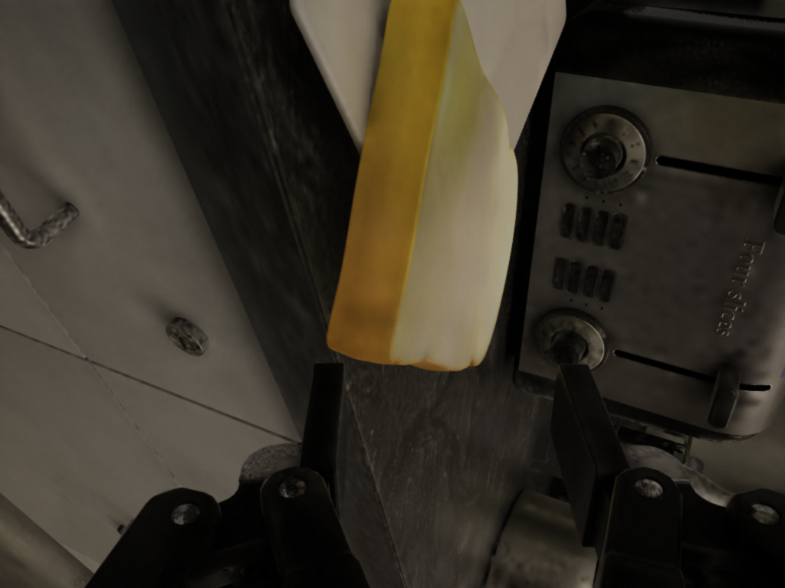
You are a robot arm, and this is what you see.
Q1. Give the along-axis distance from the fingertip plane to the spot at pixel [560, 4]. In meters, please.
A1. 0.245 m

Q2. Suppose you drive the end effector forward by 0.016 m. Would you still come up short of the bread slice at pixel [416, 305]?
A2. Yes

Q3. Find the offset of the spot at pixel [181, 396] from the fingertip point, expressed in the gripper frame. In meters, please.
A3. Left: 0.138 m, then down: 0.150 m, then forward: 0.193 m

Q4. Is 0.6 m more than the distance from the fingertips to the spot at pixel [632, 200]?
A4. Yes

Q5. how far to strafe and how far to raise or lower to aim at the bread slice
In meters, please.
A5. Left: 0.007 m, then up: 0.002 m

Q6. Is the spot at pixel [560, 4] on the gripper's line, within 0.049 m?
A6. No

